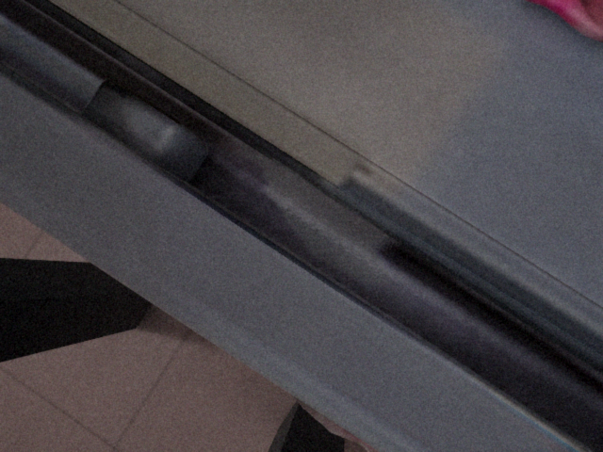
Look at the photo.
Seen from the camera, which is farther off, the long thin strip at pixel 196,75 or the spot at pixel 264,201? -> the spot at pixel 264,201
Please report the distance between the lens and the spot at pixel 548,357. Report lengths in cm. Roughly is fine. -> approx. 20 cm
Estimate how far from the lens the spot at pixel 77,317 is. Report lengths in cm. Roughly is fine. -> approx. 139 cm
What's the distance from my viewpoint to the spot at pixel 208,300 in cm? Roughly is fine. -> approx. 16 cm
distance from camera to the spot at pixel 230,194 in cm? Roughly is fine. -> approx. 21 cm
